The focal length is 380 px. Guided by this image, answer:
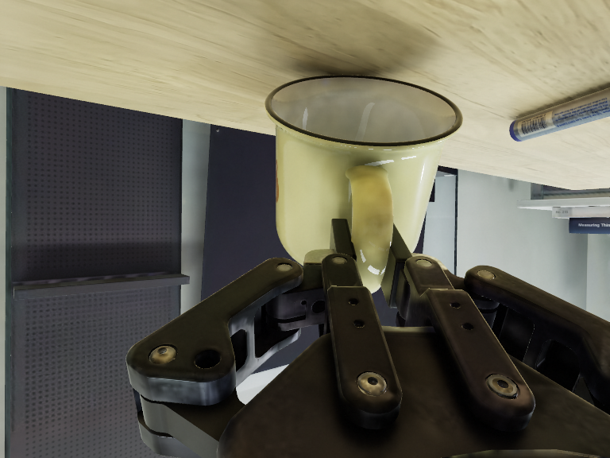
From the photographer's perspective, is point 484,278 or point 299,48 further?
point 299,48

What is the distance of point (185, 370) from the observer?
0.080 m

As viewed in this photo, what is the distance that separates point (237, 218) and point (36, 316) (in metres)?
0.434

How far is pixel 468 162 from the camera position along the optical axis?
54.1 centimetres

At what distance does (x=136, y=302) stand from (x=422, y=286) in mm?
818

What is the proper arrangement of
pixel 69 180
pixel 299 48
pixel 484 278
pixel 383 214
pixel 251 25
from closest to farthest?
pixel 484 278 < pixel 383 214 < pixel 251 25 < pixel 299 48 < pixel 69 180

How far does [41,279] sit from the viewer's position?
71.0 centimetres

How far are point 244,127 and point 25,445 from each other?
0.758m

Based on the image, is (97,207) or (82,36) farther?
(97,207)

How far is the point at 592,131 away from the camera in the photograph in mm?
363

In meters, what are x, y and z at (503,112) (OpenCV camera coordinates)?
(0.157, -0.092, 0.301)

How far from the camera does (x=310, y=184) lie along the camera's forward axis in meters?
0.176

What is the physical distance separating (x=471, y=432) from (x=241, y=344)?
63mm

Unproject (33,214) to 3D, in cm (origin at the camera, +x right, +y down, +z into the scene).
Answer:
(-50.0, -2.7, 70.1)

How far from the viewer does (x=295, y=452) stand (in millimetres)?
67

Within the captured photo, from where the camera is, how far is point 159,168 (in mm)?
841

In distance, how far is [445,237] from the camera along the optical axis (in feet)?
5.126

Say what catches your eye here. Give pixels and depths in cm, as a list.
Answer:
- dark blue book [584, 224]: 103.1 cm
- white book [605, 209]: 99.5 cm
- marker [520, 129]: 30.5 cm
